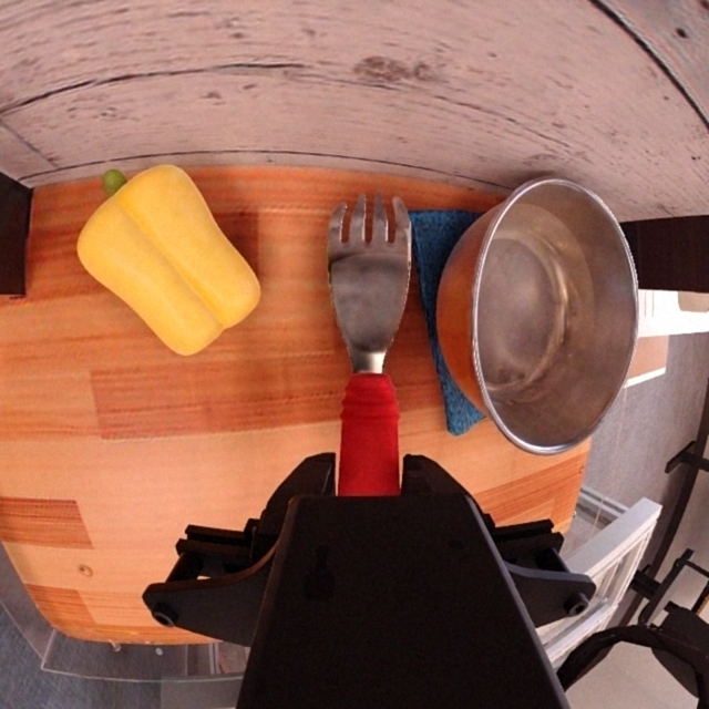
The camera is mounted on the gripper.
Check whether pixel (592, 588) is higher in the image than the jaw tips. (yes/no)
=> no
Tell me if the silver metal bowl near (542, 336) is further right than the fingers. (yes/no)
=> yes
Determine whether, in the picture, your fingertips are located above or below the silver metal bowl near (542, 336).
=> below
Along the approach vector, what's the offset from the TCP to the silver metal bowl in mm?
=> 69
